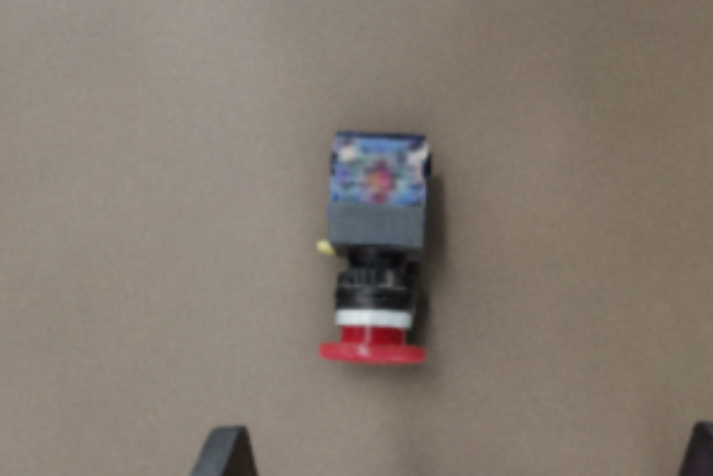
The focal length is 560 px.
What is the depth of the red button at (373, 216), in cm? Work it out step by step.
Real span ≈ 7.7 cm
Opposite edges: (369, 362), (376, 133)
Span in the image = sqrt((376 - 369)^2 + (362 - 133)^2) = 229 px
Depth = focal length * real span / span in the image = 560 * 7.7 / 229 = 18.8 cm
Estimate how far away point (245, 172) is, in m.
0.218
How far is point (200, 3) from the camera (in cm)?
21.8
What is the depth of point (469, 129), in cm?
22.0
